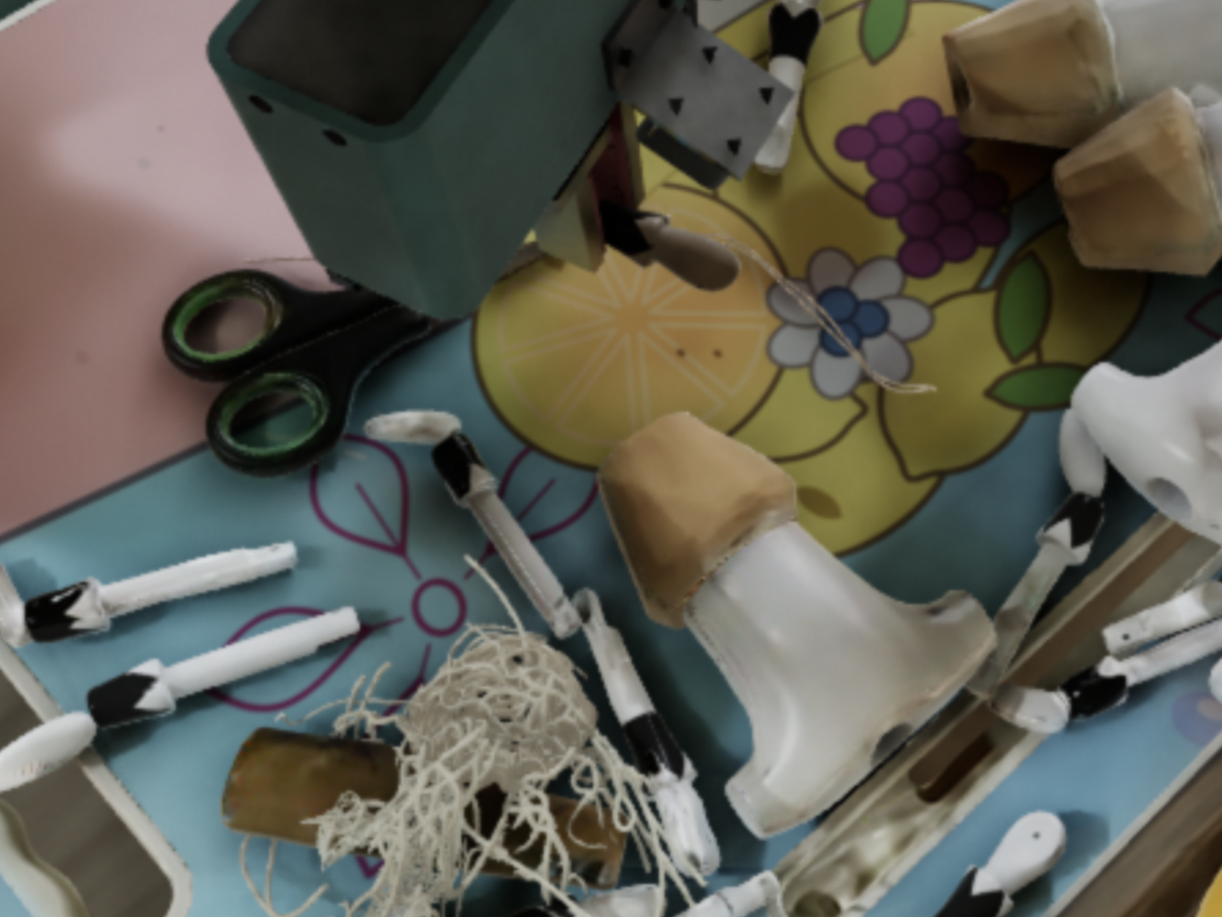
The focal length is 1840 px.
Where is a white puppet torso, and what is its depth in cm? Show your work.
Position in the image: (800, 687)
Edges: (620, 442), (893, 749)
Span in the image = √((893 − 620)² + (749 − 442)²) = 411 px
Real span ≈ 10.6 cm
Distance = focal length × real span ÷ span in the image = 1840 × 10.6 ÷ 411 = 47.5 cm
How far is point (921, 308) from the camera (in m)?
0.543
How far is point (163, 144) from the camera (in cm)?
53.7
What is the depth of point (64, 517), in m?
0.484
